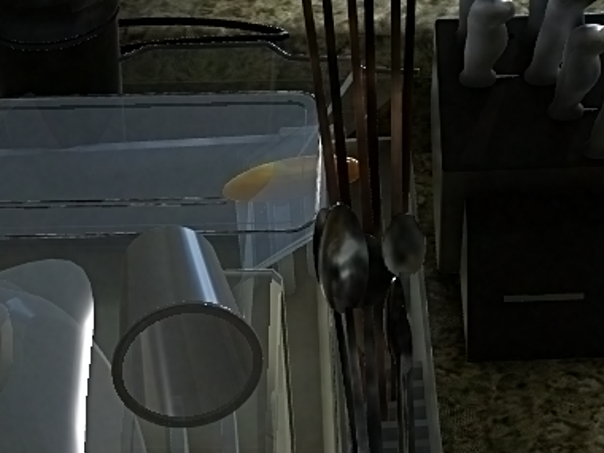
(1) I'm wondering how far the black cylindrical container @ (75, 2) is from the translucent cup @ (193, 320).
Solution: 0.29 m or so.
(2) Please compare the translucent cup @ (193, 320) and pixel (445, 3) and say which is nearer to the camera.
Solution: Going with the translucent cup @ (193, 320).
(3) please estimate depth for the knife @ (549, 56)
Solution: I'd estimate 1.25 m.
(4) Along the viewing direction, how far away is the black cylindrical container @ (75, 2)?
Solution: The camera is 1.36 m from the black cylindrical container @ (75, 2).
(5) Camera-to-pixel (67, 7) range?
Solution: 1.36 m.
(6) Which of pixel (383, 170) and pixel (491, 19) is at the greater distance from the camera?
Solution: Probably pixel (383, 170).
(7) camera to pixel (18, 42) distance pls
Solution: Maybe 1.37 m.
